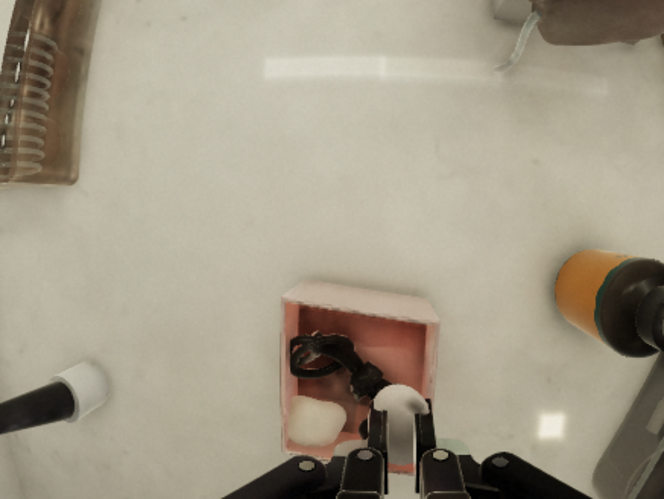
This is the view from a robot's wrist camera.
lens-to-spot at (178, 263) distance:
274 millimeters
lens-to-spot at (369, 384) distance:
214 millimeters
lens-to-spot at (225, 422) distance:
277 millimeters
